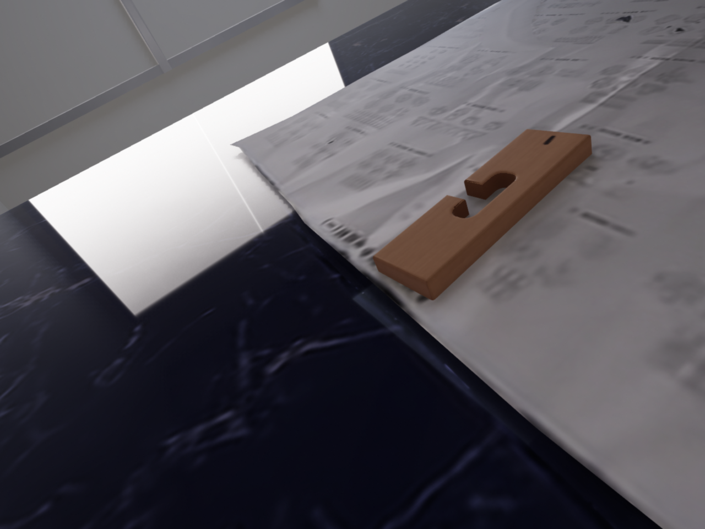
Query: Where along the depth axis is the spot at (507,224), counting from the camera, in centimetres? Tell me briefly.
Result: The depth is 15.7 cm.
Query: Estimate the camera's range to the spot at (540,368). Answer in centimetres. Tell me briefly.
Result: Approximately 11.4 cm.
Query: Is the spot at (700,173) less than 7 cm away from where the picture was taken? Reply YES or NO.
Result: NO.
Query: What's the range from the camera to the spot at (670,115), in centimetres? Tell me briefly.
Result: It's 17.8 cm away.
